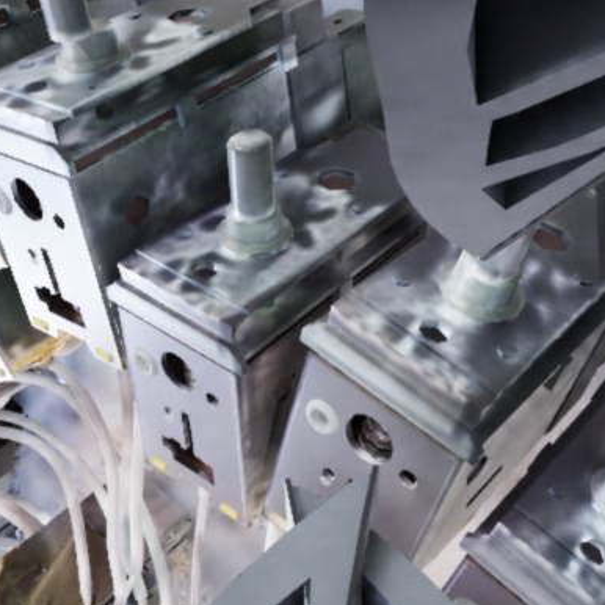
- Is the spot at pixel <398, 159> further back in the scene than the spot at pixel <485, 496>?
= no
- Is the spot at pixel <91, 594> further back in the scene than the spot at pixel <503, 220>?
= yes
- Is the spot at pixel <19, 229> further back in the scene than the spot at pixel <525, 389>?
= yes
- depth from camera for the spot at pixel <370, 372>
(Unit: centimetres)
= 11.4
